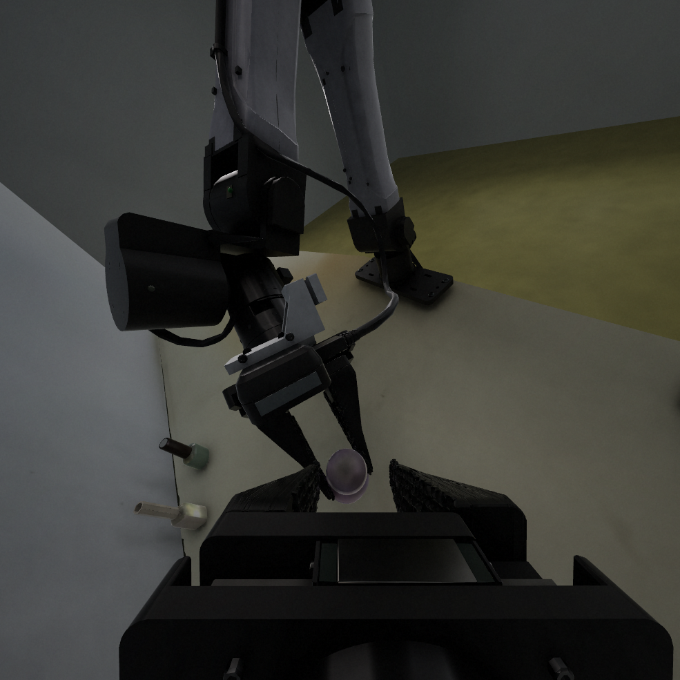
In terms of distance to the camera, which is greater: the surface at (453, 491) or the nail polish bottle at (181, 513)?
the nail polish bottle at (181, 513)
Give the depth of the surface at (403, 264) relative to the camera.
roughly 42.0 cm
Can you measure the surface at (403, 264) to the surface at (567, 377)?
roughly 27.1 cm
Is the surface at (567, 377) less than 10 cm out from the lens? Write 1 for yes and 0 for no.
0
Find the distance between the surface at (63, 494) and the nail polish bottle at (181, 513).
roughly 11.5 cm
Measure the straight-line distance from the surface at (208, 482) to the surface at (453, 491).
roughly 39.0 cm
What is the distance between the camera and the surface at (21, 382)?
roughly 28.7 cm
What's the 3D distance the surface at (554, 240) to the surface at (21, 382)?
roughly 206.7 cm
